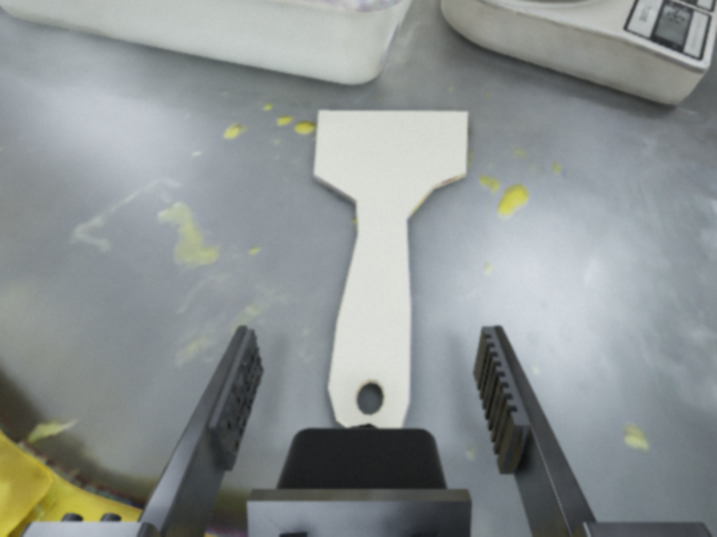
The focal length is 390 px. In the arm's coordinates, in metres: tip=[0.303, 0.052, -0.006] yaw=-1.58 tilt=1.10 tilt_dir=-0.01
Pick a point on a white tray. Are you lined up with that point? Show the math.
White tray: pixel (244, 9)
Going straight down, the gripper lands at: (371, 384)
Error right in the image ≈ -0.089 m
Error up in the image ≈ 0.239 m
Image right, in the arm's axes = (cos(yaw), sin(yaw)) = (cos(-1.58), sin(-1.58)) = (-0.009, -1.000)
Image up, in the arm's axes = (-sin(yaw), cos(yaw)) = (1.000, -0.009)
Move = error right × image right + error up × image up = -0.089 × (-0.009, -1.000) + 0.239 × (1.000, -0.009) = (0.240, 0.087) m
Goal = tip + move = (0.303, 0.052) + (0.240, 0.087) = (0.543, 0.139) m
Distance to move = √(0.240² + 0.087²) = 0.255 m
Lined up (within 0.02 m)? 0.255 ≥ 0.02, so no
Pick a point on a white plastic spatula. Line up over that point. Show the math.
White plastic spatula: pixel (415, 145)
Going straight down, the gripper lands at: (371, 384)
Error right in the image ≈ 0.029 m
Error up in the image ≈ 0.156 m
Image right, in the arm's axes = (cos(yaw), sin(yaw)) = (cos(-1.58), sin(-1.58)) = (-0.009, -1.000)
Image up, in the arm's axes = (-sin(yaw), cos(yaw)) = (1.000, -0.009)
Move = error right × image right + error up × image up = 0.029 × (-0.009, -1.000) + 0.156 × (1.000, -0.009) = (0.156, -0.030) m
Goal = tip + move = (0.303, 0.052) + (0.156, -0.030) = (0.459, 0.022) m
Distance to move = √(0.156² + (-0.030)²) = 0.159 m
Lined up before moving (within 0.02 m)? 0.159 ≥ 0.02, so no
